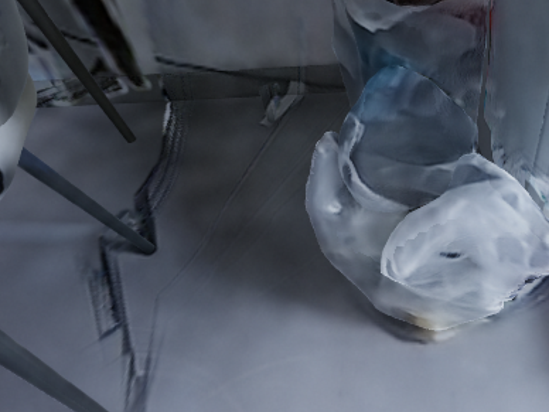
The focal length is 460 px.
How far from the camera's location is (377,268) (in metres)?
0.642

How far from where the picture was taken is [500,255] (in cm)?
50.3

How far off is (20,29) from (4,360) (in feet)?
1.125

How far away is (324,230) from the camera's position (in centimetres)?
69.0

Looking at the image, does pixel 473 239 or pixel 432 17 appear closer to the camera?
pixel 473 239

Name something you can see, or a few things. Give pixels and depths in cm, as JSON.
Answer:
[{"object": "translucent bag", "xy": [460, 258], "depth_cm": 52.7}]

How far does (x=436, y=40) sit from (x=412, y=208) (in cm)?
24.6

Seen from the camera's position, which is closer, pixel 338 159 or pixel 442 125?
pixel 442 125

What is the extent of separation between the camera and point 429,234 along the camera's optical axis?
0.501 m

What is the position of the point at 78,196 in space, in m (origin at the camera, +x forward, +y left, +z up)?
(0.780, 0.284, 0.018)

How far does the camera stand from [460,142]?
1.964ft

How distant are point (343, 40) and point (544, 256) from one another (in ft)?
1.542

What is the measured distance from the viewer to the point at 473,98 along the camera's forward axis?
70.4cm

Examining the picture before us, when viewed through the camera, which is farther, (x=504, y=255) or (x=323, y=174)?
(x=323, y=174)

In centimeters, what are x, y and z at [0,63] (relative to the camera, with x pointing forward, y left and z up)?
(50.4, 25.5, 14.1)

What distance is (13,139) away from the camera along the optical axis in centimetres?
52.1

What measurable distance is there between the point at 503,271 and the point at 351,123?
0.284m

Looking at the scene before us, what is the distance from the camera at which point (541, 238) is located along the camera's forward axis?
43.0 cm
